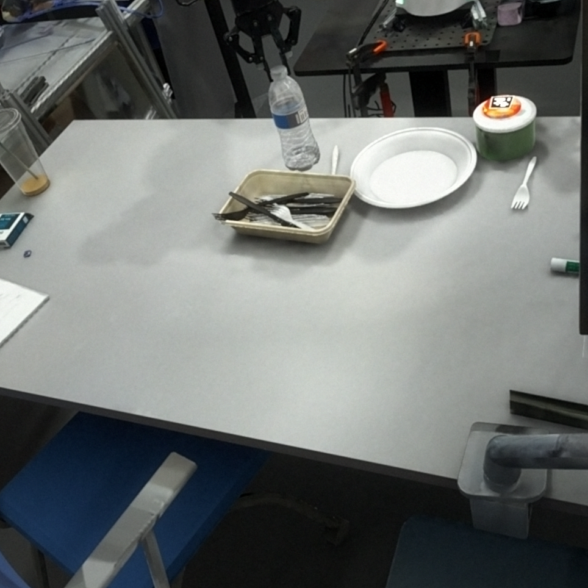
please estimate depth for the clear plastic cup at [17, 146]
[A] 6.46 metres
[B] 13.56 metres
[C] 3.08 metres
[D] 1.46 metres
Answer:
[D] 1.46 metres
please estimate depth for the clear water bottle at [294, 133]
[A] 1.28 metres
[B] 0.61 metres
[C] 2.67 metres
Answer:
[A] 1.28 metres
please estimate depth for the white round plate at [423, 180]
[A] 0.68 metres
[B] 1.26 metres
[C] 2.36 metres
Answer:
[B] 1.26 metres
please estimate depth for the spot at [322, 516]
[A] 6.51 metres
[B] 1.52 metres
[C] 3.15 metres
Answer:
[B] 1.52 metres
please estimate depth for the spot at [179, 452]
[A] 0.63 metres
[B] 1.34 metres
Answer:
[B] 1.34 metres
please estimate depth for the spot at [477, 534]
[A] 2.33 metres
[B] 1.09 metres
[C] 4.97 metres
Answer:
[B] 1.09 metres
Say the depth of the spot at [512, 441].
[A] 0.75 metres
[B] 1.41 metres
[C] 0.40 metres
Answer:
[A] 0.75 metres
